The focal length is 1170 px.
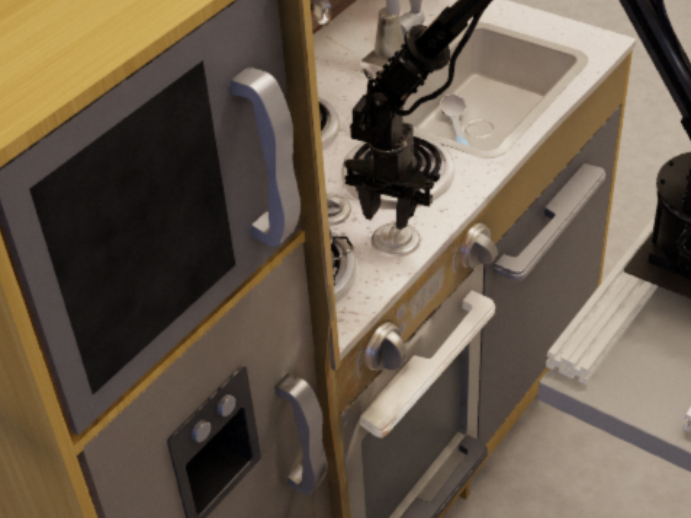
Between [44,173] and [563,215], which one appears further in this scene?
[563,215]

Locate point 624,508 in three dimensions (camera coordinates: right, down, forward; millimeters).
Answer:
(416, 372, 1754)

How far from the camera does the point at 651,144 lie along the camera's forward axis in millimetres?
2388

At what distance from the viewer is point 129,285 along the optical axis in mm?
885

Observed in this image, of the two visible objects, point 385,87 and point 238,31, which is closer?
point 238,31

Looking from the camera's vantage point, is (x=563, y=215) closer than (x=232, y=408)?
No

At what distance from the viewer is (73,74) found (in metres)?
0.78

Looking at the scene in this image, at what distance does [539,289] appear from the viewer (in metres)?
1.65

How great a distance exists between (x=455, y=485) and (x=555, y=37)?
0.62 meters

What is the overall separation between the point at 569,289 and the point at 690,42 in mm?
1114

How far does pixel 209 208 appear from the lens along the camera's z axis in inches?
36.77

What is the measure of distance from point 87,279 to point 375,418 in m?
0.53

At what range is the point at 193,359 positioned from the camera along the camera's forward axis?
3.274 ft

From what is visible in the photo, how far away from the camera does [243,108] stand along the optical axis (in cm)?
92.2

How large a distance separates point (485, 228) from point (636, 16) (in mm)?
425

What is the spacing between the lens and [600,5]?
2.78 m

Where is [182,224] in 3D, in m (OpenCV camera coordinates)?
(-0.127, -0.027, 0.911)
